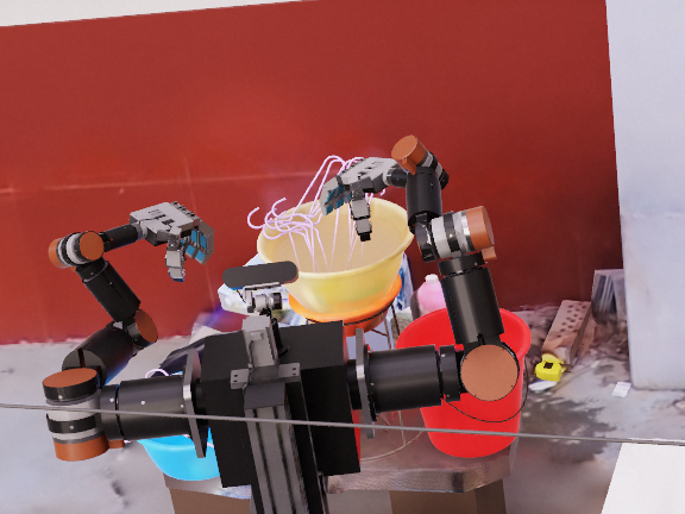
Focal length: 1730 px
What distance separates the spot at pixel (272,305) from the orange basin at pixel (351,315)? Reply in plain English.
The distance of the spot at pixel (272,305) from the orange basin at pixel (351,315) is about 2.1 ft.
Which one is more distant from the lens: the spot at pixel (275,324) or the orange basin at pixel (351,315)? Reply in plain English.
Out of the spot at pixel (275,324) and the orange basin at pixel (351,315), the one further from the camera is the orange basin at pixel (351,315).
How far does the camera sit from the spot at pixel (240,395)? Reply in plain English.
The distance between the lens and the spot at pixel (240,395) is 11.5 ft.
The spot at pixel (167,428) is how far from the camera? Reply in plain English.
The estimated depth of the spot at pixel (167,428) from the camera is 12.2 ft.
Could you estimate how far the spot at pixel (272,305) is from the camera? Reply in plain English.
The distance from the camera to the spot at pixel (272,305) is 11.9 ft.
Estimate the distance from the camera to the spot at pixel (369,458). Reply in plain English.
The camera is separated from the spot at pixel (369,458) by 14.5 ft.
What's the camera depth reading for the spot at pixel (319,364)? Reply in plain English.
The spot at pixel (319,364) is at a depth of 11.9 ft.
